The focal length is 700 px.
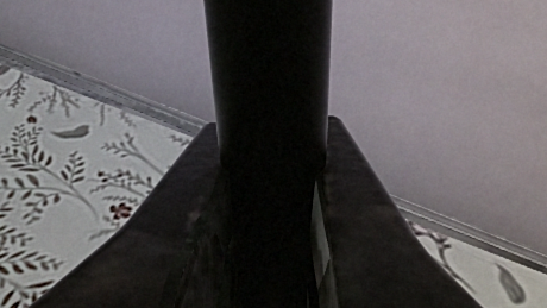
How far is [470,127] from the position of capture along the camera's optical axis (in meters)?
0.43

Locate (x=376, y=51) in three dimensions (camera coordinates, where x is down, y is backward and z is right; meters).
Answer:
(-0.064, -0.434, 0.064)

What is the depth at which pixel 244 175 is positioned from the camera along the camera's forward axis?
0.243 feet

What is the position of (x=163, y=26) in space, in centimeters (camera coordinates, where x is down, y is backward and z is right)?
(-9.5, -51.9, -8.2)

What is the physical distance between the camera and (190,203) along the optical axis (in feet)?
0.23

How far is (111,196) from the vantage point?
0.50m

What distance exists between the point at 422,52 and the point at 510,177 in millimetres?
102

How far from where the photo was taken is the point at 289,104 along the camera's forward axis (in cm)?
6.7

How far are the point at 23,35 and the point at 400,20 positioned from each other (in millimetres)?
363

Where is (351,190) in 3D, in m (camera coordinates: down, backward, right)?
(0.004, -0.073, 0.008)

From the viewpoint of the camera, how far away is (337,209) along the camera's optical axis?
6.8cm

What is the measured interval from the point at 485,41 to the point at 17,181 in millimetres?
336

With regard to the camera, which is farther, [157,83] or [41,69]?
[41,69]

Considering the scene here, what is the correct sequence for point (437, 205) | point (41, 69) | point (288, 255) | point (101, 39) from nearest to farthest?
point (288, 255)
point (437, 205)
point (101, 39)
point (41, 69)

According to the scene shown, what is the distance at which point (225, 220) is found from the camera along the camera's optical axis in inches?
2.95

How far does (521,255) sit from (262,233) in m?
0.44

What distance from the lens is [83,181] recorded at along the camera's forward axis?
0.51 meters

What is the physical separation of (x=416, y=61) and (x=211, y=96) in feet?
0.60

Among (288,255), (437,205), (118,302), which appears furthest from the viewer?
(437,205)

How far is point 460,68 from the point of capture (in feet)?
1.34

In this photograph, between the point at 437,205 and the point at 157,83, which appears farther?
the point at 157,83

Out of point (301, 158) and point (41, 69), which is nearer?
point (301, 158)
